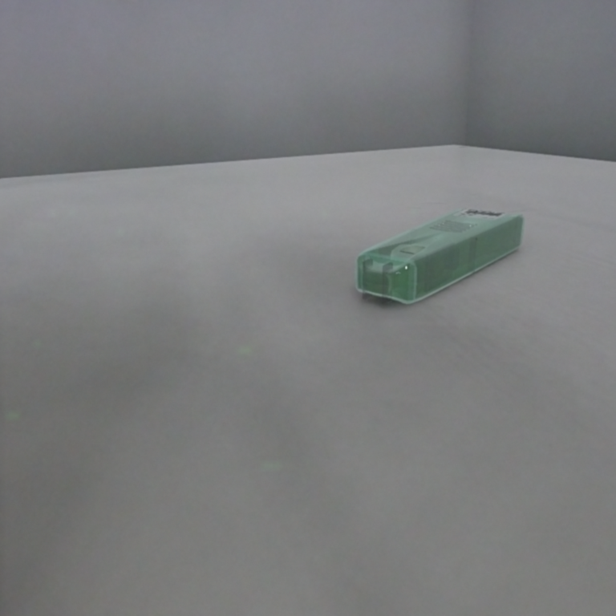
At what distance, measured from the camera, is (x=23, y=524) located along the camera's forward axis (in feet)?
0.244

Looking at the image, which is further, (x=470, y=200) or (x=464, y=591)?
(x=470, y=200)

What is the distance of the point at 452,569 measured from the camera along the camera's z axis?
0.211ft

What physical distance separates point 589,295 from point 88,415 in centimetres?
13.9

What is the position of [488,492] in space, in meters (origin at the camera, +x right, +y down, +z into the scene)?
(0.028, 0.028, 0.076)

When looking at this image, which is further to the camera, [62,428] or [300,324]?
[300,324]

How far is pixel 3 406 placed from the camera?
105 mm

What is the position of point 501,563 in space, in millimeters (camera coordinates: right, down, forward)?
(25, 33, 65)

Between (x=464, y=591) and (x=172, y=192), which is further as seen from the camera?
(x=172, y=192)

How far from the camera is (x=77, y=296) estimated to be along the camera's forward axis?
16.6 centimetres

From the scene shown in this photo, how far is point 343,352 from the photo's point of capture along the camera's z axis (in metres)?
0.121

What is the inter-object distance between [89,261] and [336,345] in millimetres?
129

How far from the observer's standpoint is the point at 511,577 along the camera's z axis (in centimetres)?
6.3

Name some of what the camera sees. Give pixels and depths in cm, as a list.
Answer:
- translucent green case (460, 249): 15.7 cm

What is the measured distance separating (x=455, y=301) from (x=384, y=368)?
47mm

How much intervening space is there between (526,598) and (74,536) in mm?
61

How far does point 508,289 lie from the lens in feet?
0.510

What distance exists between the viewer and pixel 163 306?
154 mm
